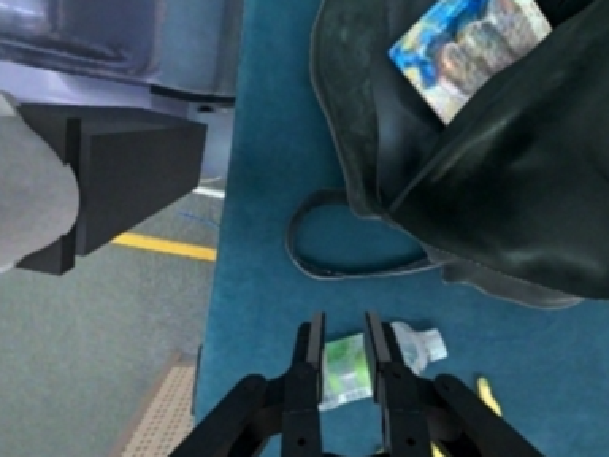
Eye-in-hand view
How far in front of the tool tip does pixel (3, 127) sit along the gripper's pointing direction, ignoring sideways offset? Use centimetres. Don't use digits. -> thirteen centimetres
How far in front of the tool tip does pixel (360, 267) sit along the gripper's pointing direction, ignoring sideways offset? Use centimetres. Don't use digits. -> nineteen centimetres
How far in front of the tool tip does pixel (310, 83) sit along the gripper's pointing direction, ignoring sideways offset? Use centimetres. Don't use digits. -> eighteen centimetres
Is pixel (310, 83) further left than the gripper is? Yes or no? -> yes
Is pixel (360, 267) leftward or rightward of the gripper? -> right
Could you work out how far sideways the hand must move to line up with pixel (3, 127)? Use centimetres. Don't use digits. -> left twenty-nine centimetres
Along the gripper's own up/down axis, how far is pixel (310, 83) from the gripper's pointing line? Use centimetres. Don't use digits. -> up fifteen centimetres
